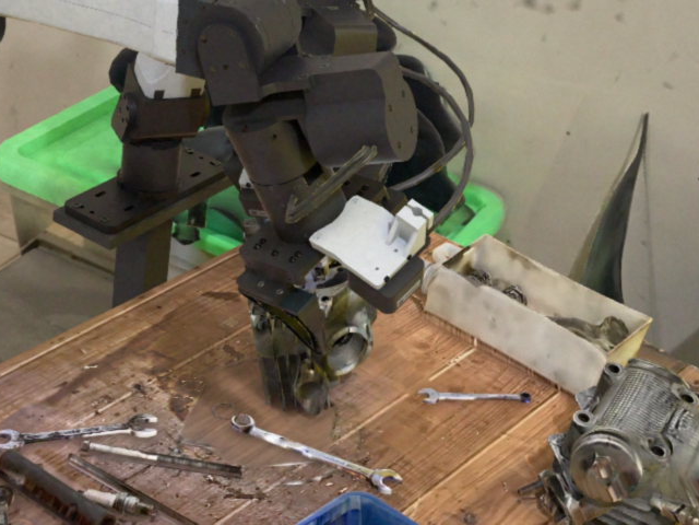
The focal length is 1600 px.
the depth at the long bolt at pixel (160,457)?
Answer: About 4.5 ft
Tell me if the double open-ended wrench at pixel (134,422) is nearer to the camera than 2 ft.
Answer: No
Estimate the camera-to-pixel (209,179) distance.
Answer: About 5.8 ft
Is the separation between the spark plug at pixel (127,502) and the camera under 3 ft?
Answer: No
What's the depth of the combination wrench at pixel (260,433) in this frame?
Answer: About 4.6 ft
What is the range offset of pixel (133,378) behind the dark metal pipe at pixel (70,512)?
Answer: About 0.6 ft
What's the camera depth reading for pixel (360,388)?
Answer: About 4.9 ft
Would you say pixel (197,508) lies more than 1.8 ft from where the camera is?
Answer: Yes
